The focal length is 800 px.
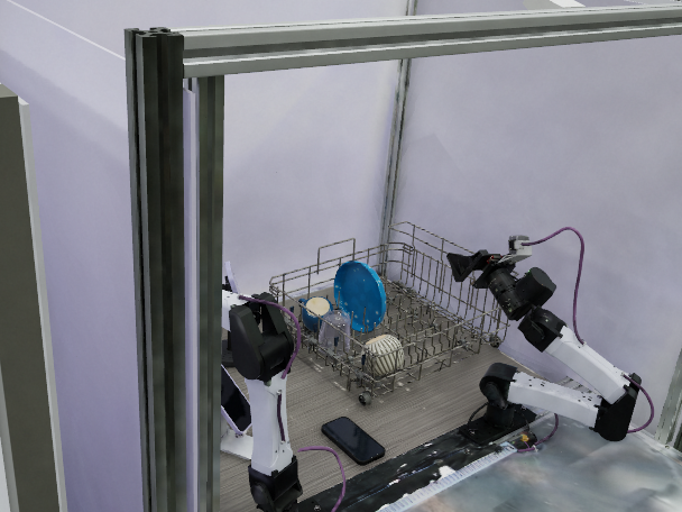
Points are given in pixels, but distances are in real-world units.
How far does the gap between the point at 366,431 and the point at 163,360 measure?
103.5 cm

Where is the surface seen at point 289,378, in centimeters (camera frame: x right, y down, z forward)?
(-12.6, 30.4, 197.3)

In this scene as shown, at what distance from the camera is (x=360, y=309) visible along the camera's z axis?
7.056 feet

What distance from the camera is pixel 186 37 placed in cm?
71.6

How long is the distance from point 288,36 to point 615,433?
124.8 centimetres

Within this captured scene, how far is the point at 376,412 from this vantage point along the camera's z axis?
1.874 meters

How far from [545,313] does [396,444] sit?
0.437 m

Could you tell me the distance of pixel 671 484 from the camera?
1.723 m

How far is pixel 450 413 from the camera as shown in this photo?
1892 millimetres

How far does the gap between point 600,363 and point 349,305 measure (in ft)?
2.411

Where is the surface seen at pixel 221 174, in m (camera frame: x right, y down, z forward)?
(-0.121, -0.082, 0.804)

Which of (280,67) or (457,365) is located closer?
(280,67)

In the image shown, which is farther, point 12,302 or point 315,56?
point 315,56

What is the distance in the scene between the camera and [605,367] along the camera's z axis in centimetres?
167.5

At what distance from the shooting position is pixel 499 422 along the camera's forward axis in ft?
5.977

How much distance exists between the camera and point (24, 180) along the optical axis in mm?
681

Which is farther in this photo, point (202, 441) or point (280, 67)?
point (202, 441)

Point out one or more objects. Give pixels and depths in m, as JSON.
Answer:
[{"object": "black phone", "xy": [361, 449], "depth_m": 1.728}, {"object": "grey wire dish rack", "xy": [497, 340], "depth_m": 2.144}]
